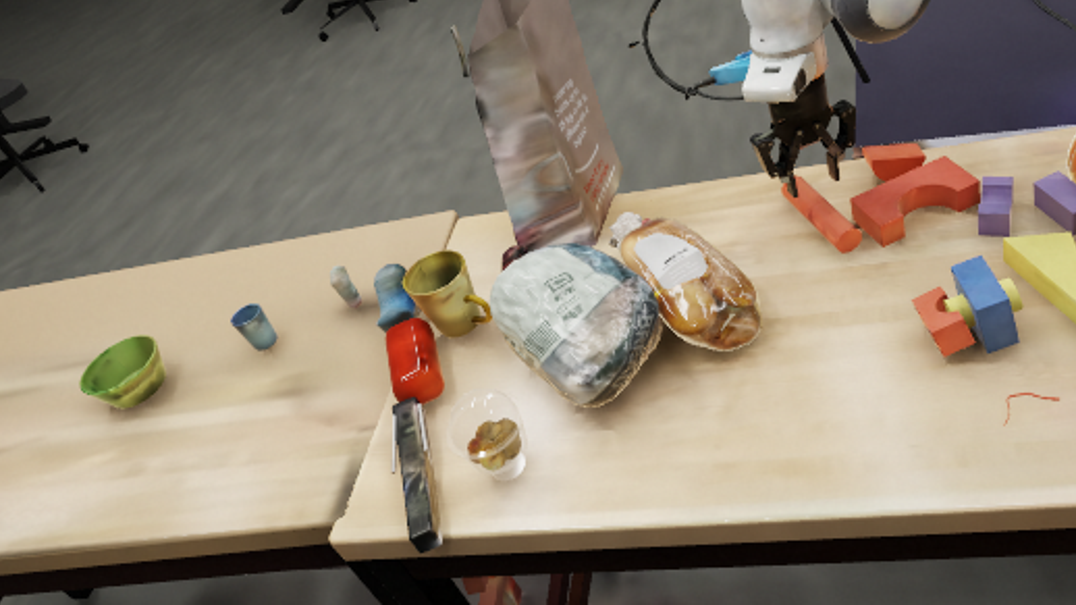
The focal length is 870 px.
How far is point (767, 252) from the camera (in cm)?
119.2
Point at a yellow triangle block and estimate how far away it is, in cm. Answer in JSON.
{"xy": [1062, 275], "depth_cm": 97.9}
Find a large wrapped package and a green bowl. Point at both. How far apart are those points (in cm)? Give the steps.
Large wrapped package: pixel (534, 308), depth ≈ 106.5 cm
Green bowl: pixel (136, 366), depth ≈ 134.8 cm
Gap in the image plane ≈ 65.9 cm
Depth gap = 134.8 - 106.5 = 28.3 cm
Total distance = √(gap in the image plane² + depth gap²) = √(65.9² + 28.3²) = 71.7 cm
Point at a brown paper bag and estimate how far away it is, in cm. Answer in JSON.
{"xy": [553, 125], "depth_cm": 121.2}
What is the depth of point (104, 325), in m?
1.487
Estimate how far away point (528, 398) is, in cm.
109.9
